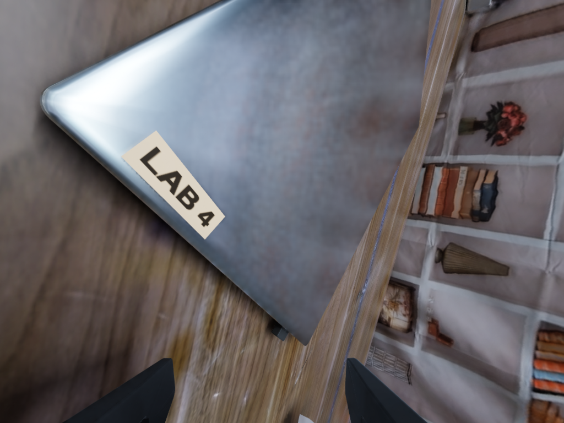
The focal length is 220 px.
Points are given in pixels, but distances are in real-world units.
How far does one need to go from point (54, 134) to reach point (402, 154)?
1.157 feet

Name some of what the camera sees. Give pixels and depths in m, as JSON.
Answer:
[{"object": "laptop", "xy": [238, 129], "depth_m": 0.090}]

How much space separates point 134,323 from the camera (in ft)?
0.32

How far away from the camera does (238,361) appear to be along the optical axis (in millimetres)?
164

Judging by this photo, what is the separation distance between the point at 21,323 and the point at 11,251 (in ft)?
0.08

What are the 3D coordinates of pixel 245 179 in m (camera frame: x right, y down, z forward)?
(-0.016, -0.014, 0.100)

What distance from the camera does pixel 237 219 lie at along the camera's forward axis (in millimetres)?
102

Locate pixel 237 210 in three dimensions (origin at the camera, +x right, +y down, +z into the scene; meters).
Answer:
(-0.020, 0.000, 0.101)

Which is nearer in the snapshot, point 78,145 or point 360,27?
point 78,145

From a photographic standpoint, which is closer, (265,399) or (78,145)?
(78,145)

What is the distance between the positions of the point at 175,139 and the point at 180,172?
0.035ft

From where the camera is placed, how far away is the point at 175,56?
68 millimetres

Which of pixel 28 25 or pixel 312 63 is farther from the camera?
pixel 312 63

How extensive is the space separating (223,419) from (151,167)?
0.638 feet

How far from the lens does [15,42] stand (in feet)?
0.19

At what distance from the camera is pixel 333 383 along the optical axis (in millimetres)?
410

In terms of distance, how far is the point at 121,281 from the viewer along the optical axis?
0.09 metres

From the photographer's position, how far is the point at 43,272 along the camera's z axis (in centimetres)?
7.1
